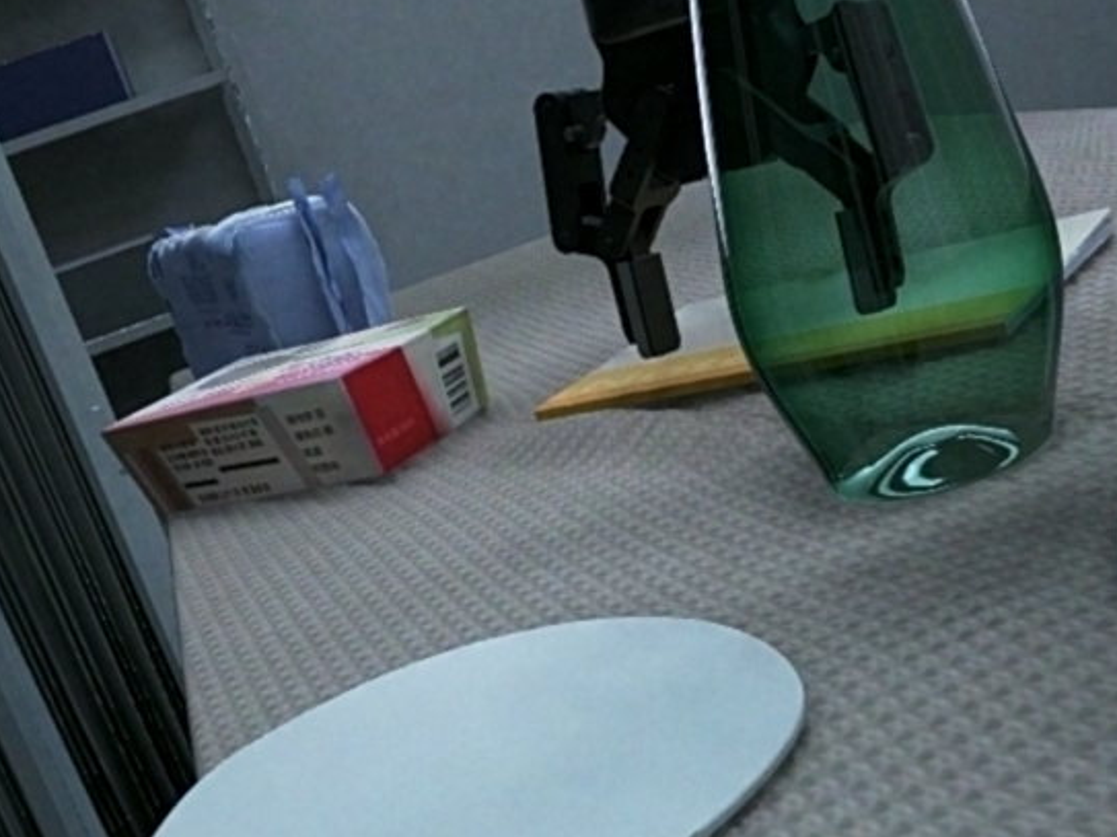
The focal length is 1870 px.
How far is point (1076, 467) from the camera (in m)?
0.53
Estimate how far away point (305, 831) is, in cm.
44.3
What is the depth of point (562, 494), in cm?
68.1
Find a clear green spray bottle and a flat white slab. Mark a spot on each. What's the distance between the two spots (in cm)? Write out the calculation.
Clear green spray bottle: pixel (860, 338), depth ≈ 51.4 cm
Flat white slab: pixel (562, 733), depth ≈ 44.9 cm
Difference across the image ≈ 13.2 cm
Depth difference = 51.4 - 44.9 = 6.5 cm
Total distance = sqrt(difference across the image^2 + depth difference^2) = sqrt(13.2^2 + 6.5^2) = 14.7 cm
